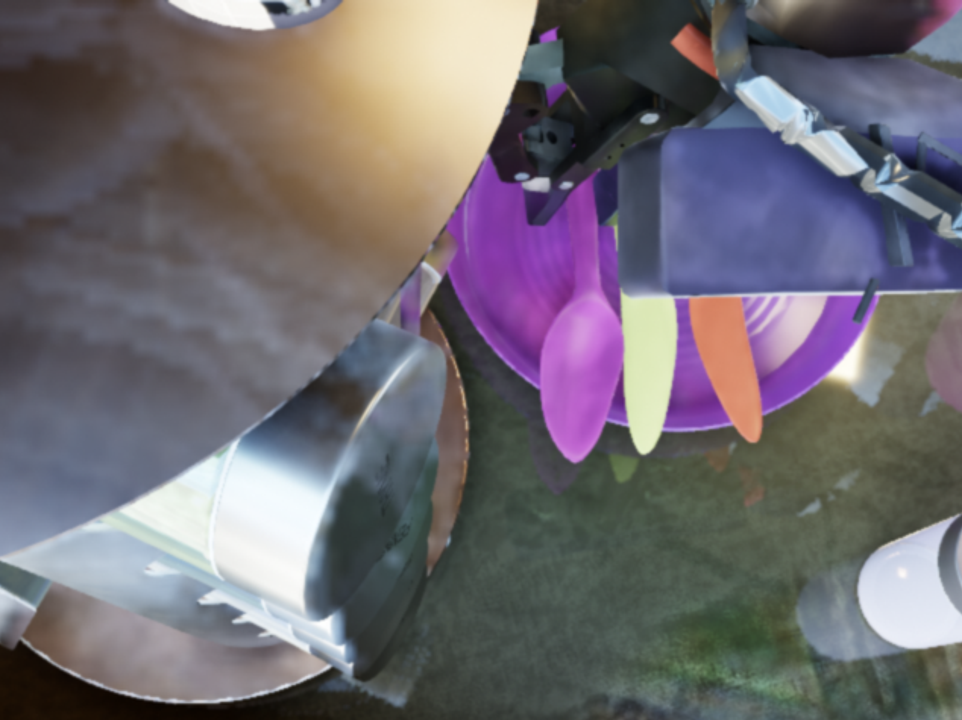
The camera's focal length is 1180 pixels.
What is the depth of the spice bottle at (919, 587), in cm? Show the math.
Physical size: about 4.1 cm
Edges: (901, 538), (942, 645)
Apparent size = sqrt((942 - 901)^2 + (645 - 538)^2) = 115 px
Depth = focal length * physical size / apparent size = 1180 * 4.1 / 115 = 42.1 cm
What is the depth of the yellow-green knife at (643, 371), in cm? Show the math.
Physical size: about 2.0 cm
Edges: (623, 372), (673, 370)
Apparent size = sqrt((673 - 623)^2 + (372 - 370)^2) = 50 px
Depth = focal length * physical size / apparent size = 1180 * 2.0 / 50 = 47.2 cm
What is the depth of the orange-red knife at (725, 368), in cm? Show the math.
Physical size: about 1.9 cm
Edges: (707, 372), (753, 363)
Apparent size = sqrt((753 - 707)^2 + (372 - 363)^2) = 47 px
Depth = focal length * physical size / apparent size = 1180 * 1.9 / 47 = 47.7 cm
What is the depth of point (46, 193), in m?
0.128
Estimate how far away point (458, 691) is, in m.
0.452
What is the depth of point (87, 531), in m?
0.174
